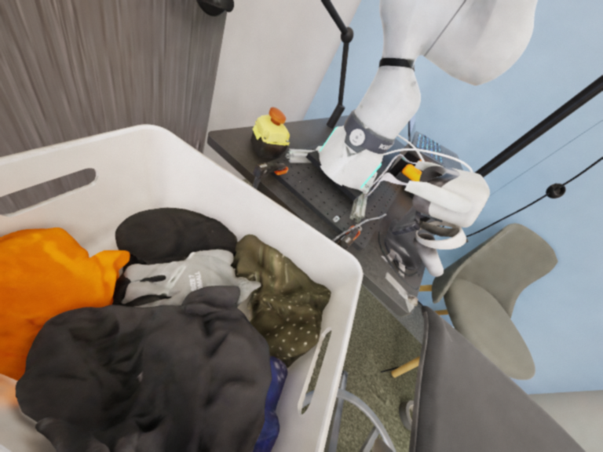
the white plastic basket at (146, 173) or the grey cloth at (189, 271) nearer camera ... grey cloth
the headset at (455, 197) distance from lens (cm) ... 40.3
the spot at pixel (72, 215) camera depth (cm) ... 29.2
